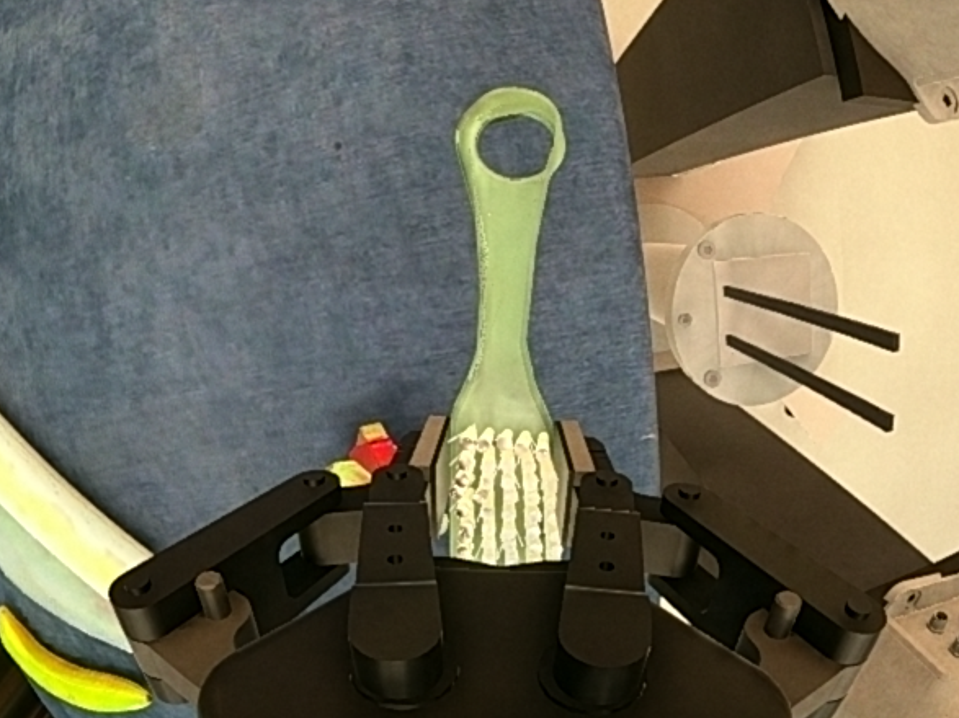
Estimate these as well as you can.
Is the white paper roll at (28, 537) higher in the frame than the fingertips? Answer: No.
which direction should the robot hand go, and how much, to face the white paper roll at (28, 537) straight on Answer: That's 35.8 cm to the left and 12.7 cm down.
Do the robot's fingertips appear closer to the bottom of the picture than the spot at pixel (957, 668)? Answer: No.
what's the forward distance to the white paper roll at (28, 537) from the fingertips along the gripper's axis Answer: Estimated 7.5 cm.
